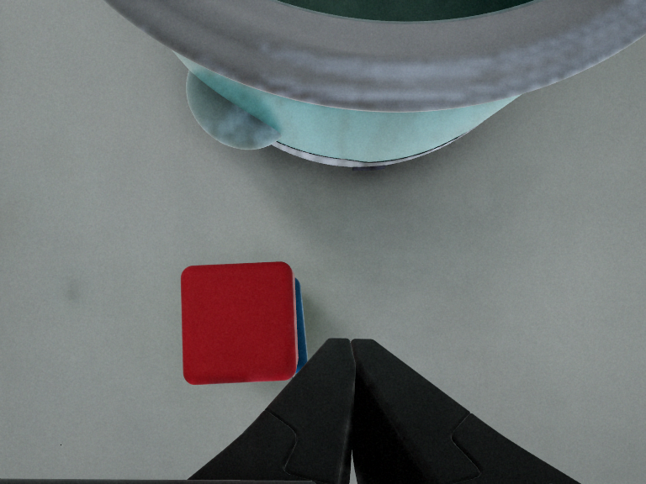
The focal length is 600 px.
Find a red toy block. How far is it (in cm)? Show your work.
Pixel: (222, 346)
Endpoints: (236, 263), (241, 382)
Size in pixels = √((241 − 236)² + (382 − 263)²) = 119 px
True size ≈ 2.6 cm
Depth = focal length × true size / size in pixels = 600 × 2.6 / 119 = 13.1 cm
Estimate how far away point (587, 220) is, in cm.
21.8
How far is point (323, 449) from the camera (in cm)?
6.6
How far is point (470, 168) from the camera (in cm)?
21.8
